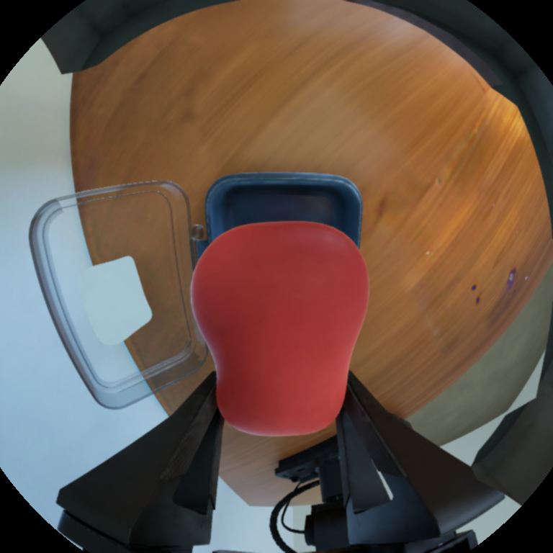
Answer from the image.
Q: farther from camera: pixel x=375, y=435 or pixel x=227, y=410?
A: Pixel x=227, y=410
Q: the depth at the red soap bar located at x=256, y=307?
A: 2.1 inches
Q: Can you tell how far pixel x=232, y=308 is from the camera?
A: 2.1 inches
